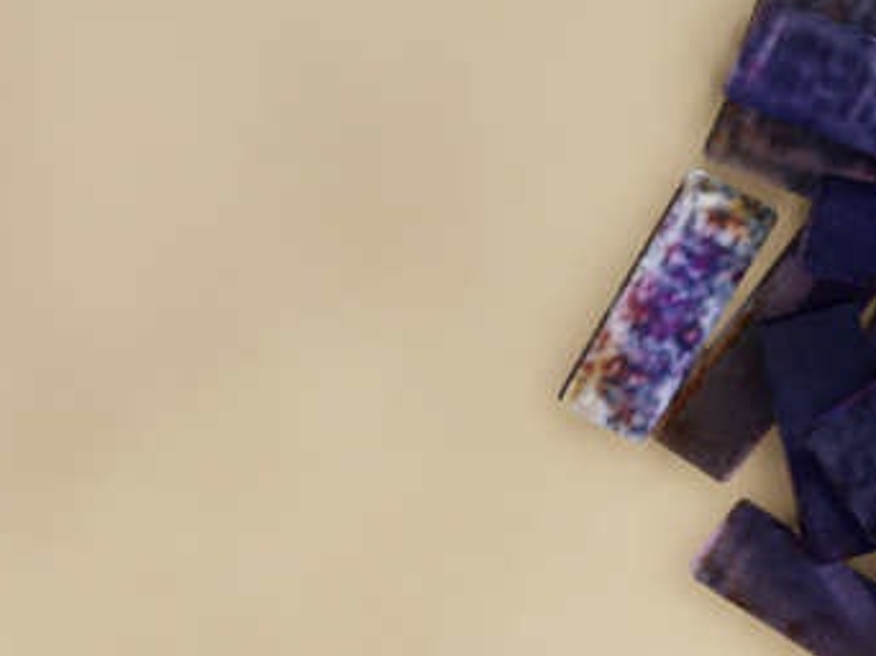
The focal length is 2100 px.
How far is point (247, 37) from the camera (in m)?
0.211
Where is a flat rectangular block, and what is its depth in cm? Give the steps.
Position in the image: (639, 324)
Opposite edges: (599, 423), (736, 189)
Span in pixels = √((736 − 599)² + (423 − 189)²) = 271 px
Actual span ≈ 2.8 cm
Depth = focal length × actual span ÷ span in pixels = 2100 × 2.8 ÷ 271 = 21.7 cm
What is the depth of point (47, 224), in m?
0.218
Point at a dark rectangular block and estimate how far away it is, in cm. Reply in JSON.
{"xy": [874, 654], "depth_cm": 23.0}
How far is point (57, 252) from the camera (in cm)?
21.9
